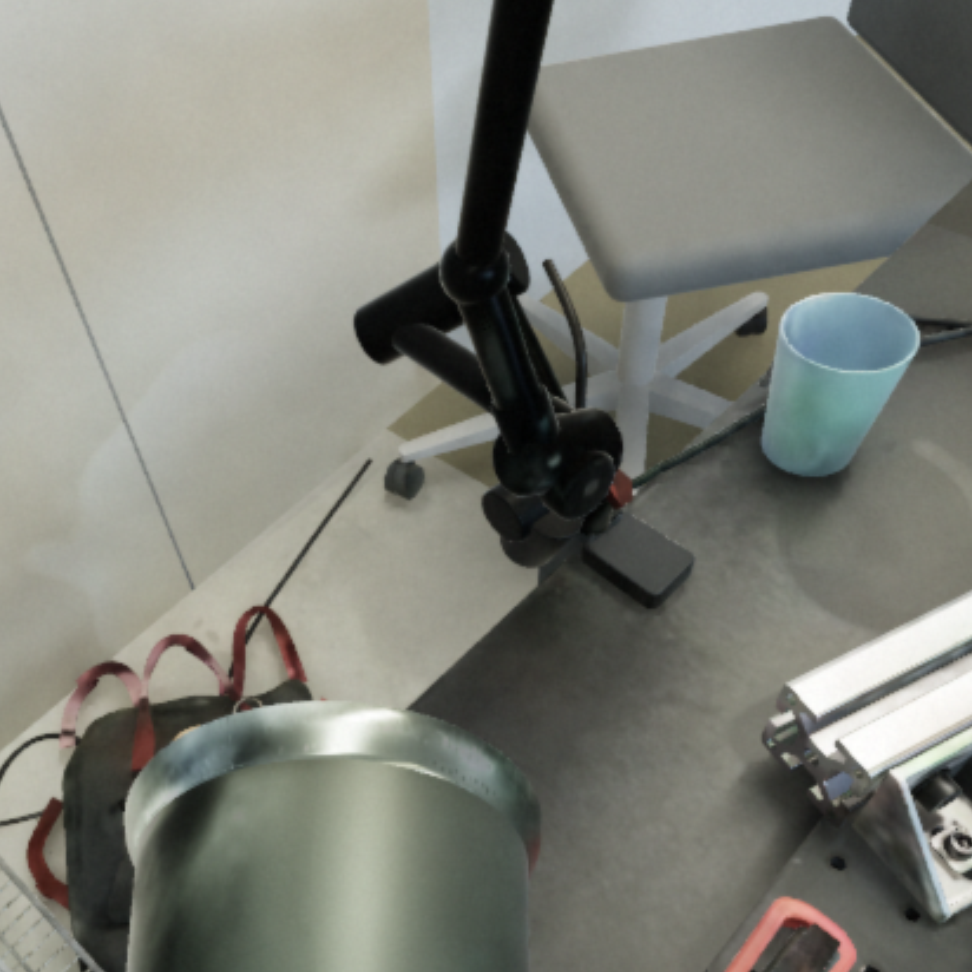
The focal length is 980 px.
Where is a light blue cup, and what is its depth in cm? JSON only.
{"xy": [824, 409], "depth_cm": 40.8}
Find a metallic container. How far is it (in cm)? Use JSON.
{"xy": [303, 881], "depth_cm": 13.6}
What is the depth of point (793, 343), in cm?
43.2
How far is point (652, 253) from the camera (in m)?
0.980
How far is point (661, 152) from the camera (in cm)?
108.1
